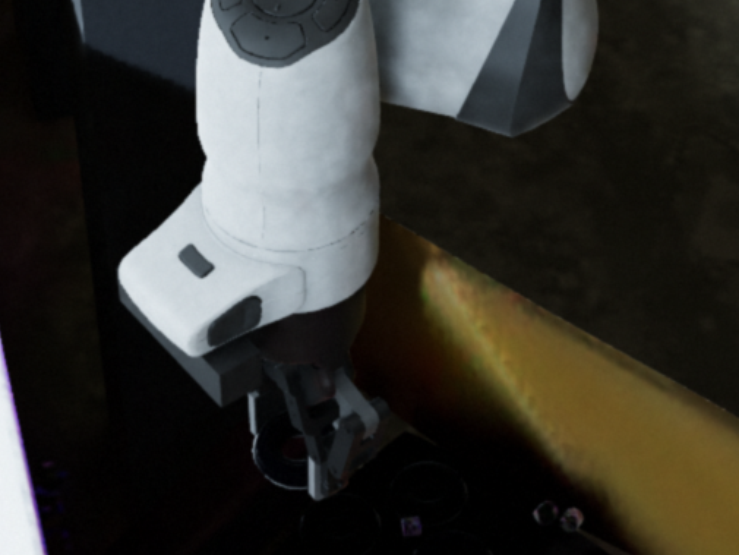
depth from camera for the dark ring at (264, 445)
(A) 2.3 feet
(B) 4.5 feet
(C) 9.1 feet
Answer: B
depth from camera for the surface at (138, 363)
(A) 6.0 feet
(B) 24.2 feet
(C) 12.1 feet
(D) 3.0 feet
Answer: A
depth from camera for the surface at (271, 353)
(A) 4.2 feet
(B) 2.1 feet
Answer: A
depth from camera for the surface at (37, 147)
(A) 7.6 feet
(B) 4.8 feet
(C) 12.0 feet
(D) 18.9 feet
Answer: A
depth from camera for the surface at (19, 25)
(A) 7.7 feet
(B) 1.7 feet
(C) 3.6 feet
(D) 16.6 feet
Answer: A
